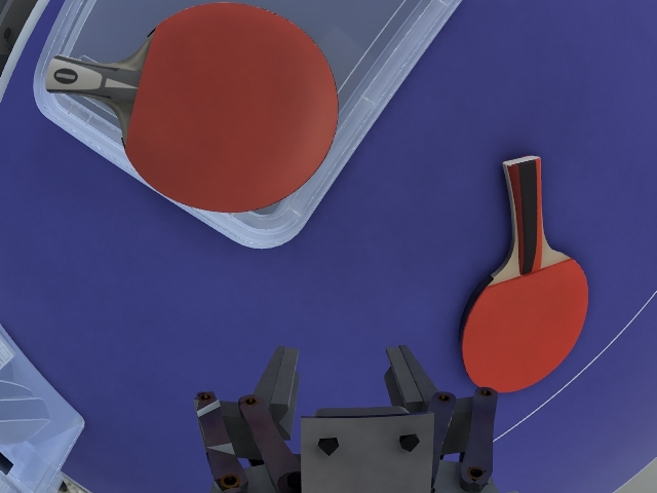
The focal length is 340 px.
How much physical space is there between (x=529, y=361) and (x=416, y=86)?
0.297 meters

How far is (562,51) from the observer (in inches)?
8.34

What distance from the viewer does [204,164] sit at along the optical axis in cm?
22.6

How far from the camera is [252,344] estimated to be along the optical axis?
315mm

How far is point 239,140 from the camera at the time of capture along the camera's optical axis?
0.221 meters

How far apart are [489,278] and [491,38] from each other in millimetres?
206

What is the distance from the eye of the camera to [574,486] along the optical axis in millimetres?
471

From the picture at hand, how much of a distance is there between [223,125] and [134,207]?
12.2 cm

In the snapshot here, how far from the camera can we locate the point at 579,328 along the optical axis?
29.4 centimetres

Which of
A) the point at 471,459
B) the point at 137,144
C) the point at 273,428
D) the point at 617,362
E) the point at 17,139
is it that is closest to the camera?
the point at 471,459

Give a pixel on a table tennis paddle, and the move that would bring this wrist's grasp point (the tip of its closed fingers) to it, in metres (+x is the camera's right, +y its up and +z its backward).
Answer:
(544, 313), offset (0.206, 0.001, -0.094)

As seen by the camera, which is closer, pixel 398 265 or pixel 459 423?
pixel 459 423

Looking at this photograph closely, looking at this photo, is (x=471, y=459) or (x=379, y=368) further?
(x=379, y=368)

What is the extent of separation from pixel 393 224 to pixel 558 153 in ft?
0.548

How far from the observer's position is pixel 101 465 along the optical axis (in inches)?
17.20

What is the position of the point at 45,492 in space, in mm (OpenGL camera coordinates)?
(-371, -322, -246)

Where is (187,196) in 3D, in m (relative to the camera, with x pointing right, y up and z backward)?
(-0.104, 0.037, -0.234)

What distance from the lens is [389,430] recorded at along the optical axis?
0.060 meters
